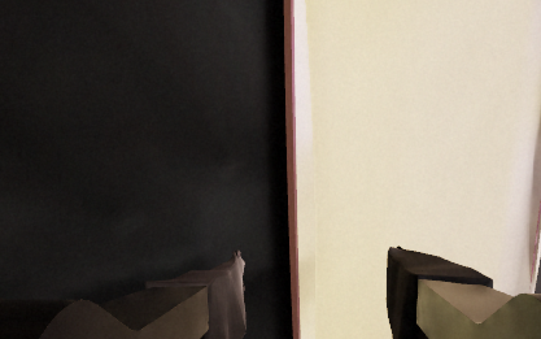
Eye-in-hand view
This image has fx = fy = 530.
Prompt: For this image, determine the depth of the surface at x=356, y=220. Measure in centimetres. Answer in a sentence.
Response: The depth is 16.5 cm.

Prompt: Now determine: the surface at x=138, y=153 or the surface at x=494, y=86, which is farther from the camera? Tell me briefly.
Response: Farther: the surface at x=494, y=86

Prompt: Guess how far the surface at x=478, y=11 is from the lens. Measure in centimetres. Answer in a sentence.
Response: It's about 17.2 cm away.

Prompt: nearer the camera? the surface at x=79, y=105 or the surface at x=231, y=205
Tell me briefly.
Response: Looks like the surface at x=79, y=105.

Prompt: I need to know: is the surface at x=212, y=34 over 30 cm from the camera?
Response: Nope

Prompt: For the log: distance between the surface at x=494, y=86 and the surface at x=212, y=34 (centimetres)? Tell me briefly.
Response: Looks like 12.1 cm.

